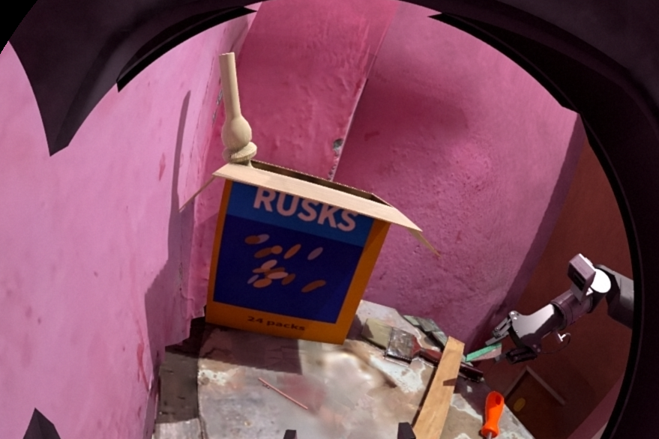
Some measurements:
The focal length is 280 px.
How far forward must the end effector still travel before its fingertips draw level with pixel (229, 164)?
0.132m.
Move the jaws to point at the cream turned wooden spindle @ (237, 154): how far each way?
Left by 0.117m, up by 0.234m.
on the wrist cam picture how far up or down is the cardboard box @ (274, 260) from where the fingers aim
Up by 0.112m.
Which way, and how far, should the hand shift sideways to be centered on the red handled paint brush @ (391, 338)?
Right by 0.092m.
